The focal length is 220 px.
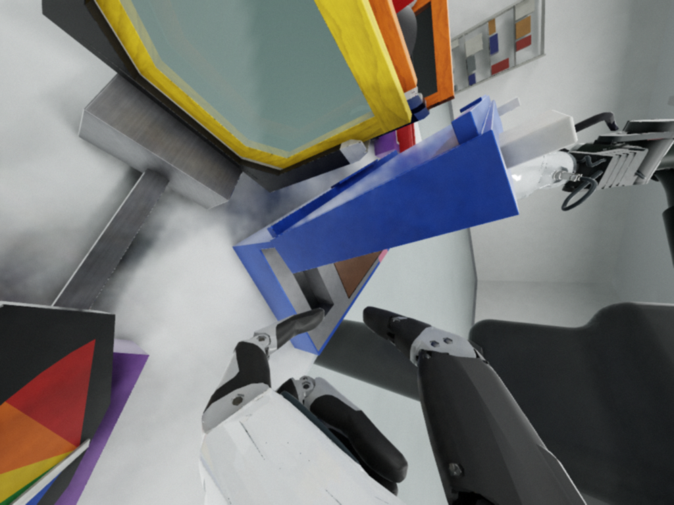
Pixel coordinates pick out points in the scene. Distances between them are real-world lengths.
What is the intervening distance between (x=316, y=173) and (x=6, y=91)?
6.87 inches

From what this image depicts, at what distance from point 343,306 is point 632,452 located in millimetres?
320

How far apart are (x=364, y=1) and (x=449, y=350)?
0.472ft

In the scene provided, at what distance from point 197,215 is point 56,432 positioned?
150 millimetres

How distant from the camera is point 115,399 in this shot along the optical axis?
117mm

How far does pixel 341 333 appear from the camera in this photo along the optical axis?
1.652ft

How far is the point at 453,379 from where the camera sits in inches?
3.24

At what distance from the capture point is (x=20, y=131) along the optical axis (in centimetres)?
12.4

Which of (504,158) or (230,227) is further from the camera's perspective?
(230,227)

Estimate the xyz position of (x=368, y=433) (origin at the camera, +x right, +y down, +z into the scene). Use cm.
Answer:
(1.2, 6.8, 8.2)

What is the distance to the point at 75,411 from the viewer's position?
0.092m

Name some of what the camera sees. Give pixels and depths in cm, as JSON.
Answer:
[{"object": "stand", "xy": [137, 110], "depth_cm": 13.4}]

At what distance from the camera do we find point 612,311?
0.319 m

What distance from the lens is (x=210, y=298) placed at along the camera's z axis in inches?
7.83

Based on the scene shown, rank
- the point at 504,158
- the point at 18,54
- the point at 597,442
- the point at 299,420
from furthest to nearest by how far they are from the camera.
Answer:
the point at 597,442 → the point at 18,54 → the point at 504,158 → the point at 299,420

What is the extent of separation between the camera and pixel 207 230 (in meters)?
0.200

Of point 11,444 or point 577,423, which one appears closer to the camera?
point 11,444

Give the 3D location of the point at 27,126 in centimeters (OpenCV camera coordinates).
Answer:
(-17.7, -7.2, 12.6)
